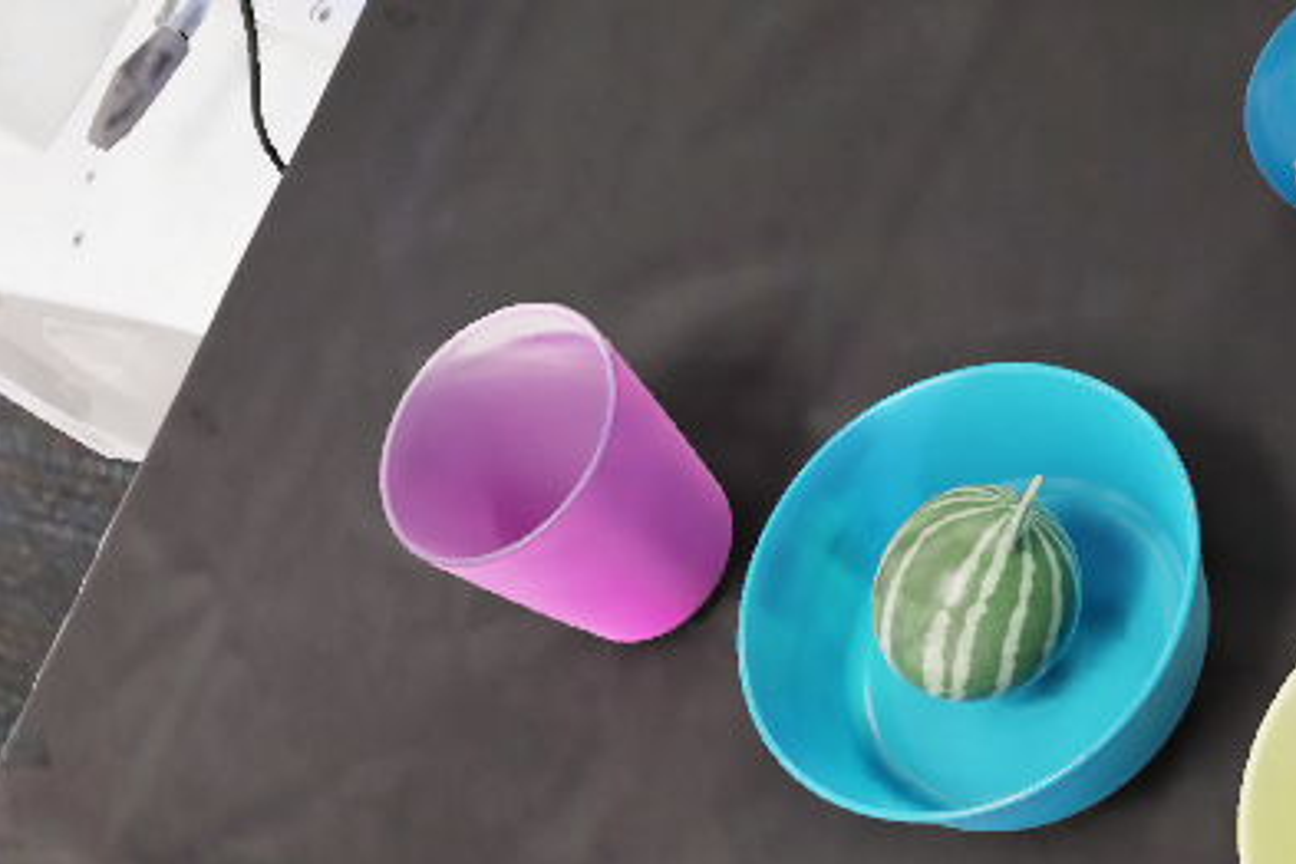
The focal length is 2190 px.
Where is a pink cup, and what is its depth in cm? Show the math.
Position in the image: (539, 446)
Endpoints: (427, 362), (683, 619)
Span in the image = √((683 − 427)² + (619 − 362)²) = 363 px
True span ≈ 10.3 cm
Depth = focal length × true span / span in the image = 2190 × 10.3 / 363 = 62.1 cm
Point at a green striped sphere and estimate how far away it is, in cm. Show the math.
Position in the image: (1007, 591)
Endpoints: (874, 628), (1078, 560)
Span in the image = √((1078 − 874)² + (628 − 560)²) = 215 px
True span ≈ 5.0 cm
Depth = focal length × true span / span in the image = 2190 × 5.0 / 215 = 50.9 cm
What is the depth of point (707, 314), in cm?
67.2
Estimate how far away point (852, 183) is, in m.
0.655
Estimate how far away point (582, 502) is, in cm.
56.8
